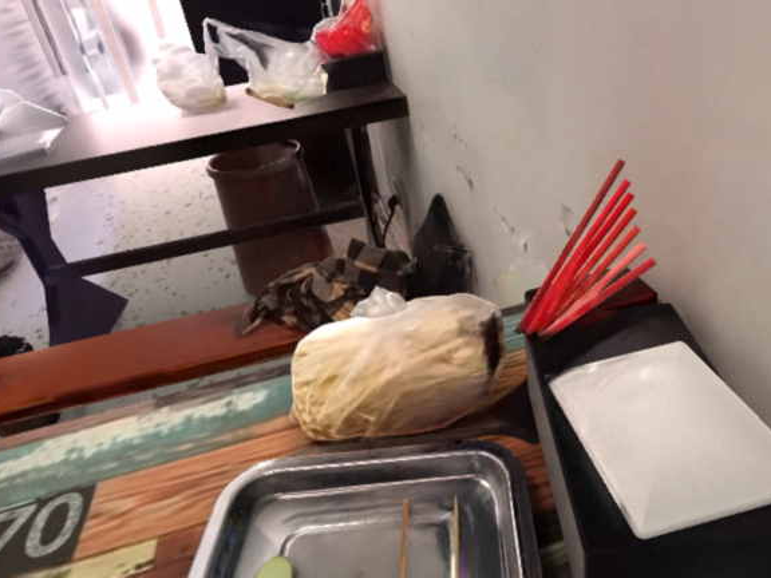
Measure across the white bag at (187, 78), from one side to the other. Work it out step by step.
Physical span ≈ 14.8 cm
Opposite edges: (176, 106), (199, 53)
Span in pixels = √((199 − 176)² + (106 − 53)²) = 58 px
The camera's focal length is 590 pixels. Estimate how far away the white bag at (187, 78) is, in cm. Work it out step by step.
Depth = focal length × physical span / span in pixels = 590 × 14.8 / 58 = 150.6 cm
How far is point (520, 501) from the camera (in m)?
0.368
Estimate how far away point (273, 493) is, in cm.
41.9
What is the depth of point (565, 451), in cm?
33.7
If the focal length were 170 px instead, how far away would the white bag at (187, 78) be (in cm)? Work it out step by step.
Depth = focal length × physical span / span in pixels = 170 × 14.8 / 58 = 43.4 cm
